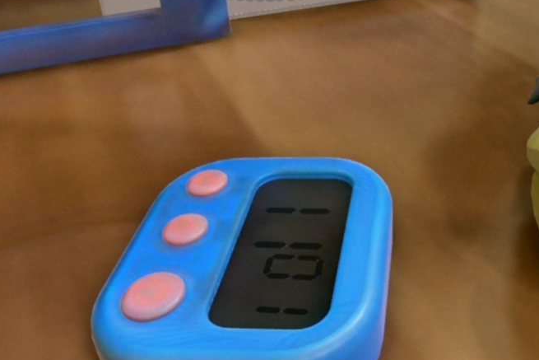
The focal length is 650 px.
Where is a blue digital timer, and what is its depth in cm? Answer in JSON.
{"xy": [234, 248], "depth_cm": 14.8}
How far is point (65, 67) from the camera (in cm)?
26.0
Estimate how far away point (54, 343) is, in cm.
14.3
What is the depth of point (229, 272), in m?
0.142
